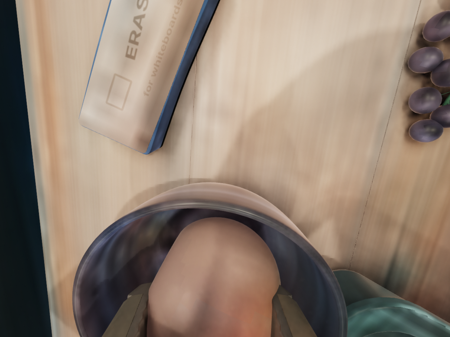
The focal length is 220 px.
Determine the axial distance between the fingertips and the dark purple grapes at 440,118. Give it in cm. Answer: 3.6 cm
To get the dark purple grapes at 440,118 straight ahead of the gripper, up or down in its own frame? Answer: up
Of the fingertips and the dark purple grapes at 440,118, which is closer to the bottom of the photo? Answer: the fingertips
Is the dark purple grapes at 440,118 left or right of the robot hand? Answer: right
